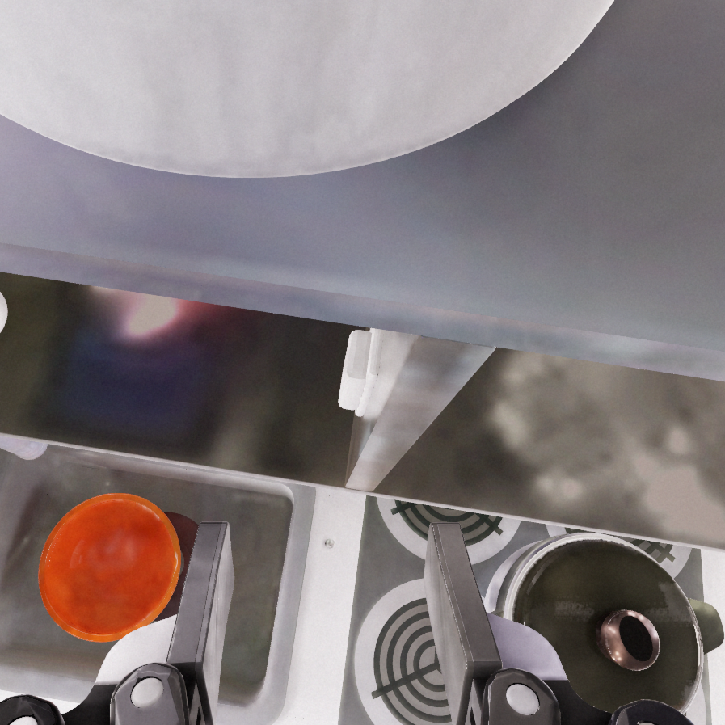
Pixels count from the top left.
For this image, determine the depth of the spot at column 193, row 172. Report lengths in cm. Tell me briefly. Answer: About 6.9 centimeters.
Is the distance from the camera to the spot at column 21, row 56 smaller than the distance from the camera to the orange bowl at column 111, row 545? Answer: yes
Depth reading at the spot at column 575, row 574? Report lengths in cm. Tell me briefly. Answer: Roughly 34.7 centimeters from the viewpoint.
What depth does the camera see the spot at column 240, row 151 at? Report lengths in cm. Tell me briefly. Answer: Approximately 6.4 centimeters.
